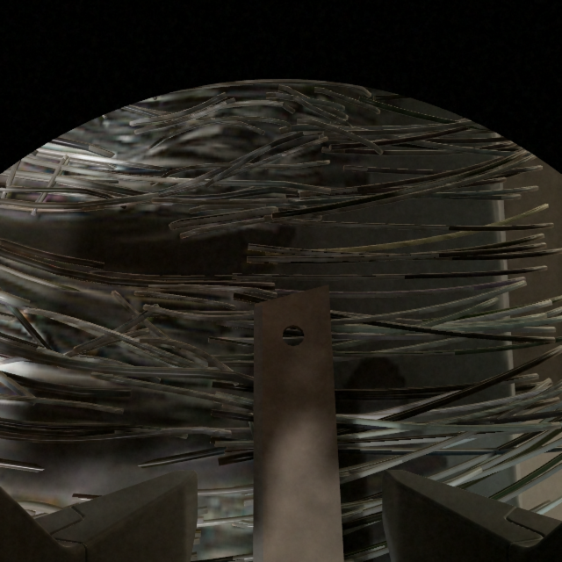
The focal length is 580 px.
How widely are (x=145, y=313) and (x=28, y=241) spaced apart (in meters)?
0.05

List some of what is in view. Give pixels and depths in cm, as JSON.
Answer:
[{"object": "metal blade", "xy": [301, 443], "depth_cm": 12.5}]

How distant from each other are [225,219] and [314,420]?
0.200 ft

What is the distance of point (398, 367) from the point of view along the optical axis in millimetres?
157

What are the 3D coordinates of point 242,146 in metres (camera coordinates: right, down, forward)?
(-0.011, -0.039, 0.168)

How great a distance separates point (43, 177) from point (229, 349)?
76 mm

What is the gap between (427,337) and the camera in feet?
0.51

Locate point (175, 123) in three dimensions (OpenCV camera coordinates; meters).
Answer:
(-0.031, -0.046, 0.169)

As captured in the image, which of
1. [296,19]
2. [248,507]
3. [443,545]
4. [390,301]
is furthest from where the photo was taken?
[390,301]

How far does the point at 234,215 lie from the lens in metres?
0.16

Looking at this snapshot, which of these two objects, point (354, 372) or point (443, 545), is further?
point (354, 372)

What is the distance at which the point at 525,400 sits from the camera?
155mm

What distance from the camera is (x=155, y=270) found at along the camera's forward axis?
16.1 cm

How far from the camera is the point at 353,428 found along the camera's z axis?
14.4 centimetres

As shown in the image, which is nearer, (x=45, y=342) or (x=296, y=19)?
(x=296, y=19)

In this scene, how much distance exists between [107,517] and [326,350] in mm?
69

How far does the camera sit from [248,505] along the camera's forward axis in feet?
0.44

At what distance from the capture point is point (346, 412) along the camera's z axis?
0.15m
